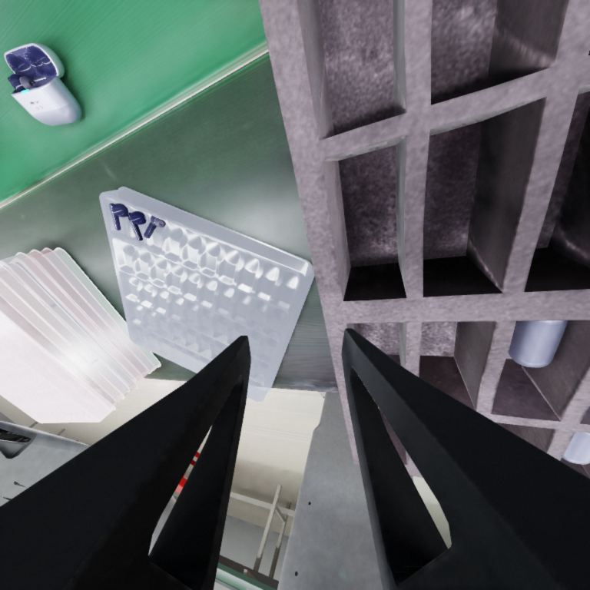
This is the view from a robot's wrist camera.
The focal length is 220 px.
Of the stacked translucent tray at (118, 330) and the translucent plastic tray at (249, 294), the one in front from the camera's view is the translucent plastic tray.
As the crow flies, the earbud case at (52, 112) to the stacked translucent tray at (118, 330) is 30.1 centimetres.
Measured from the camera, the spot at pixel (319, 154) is 11.9 centimetres away.
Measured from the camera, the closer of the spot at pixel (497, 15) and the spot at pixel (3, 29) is the spot at pixel (497, 15).
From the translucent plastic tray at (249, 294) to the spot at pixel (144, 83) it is 21.8 centimetres.
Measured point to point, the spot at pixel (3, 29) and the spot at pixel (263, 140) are 28.8 centimetres apart.
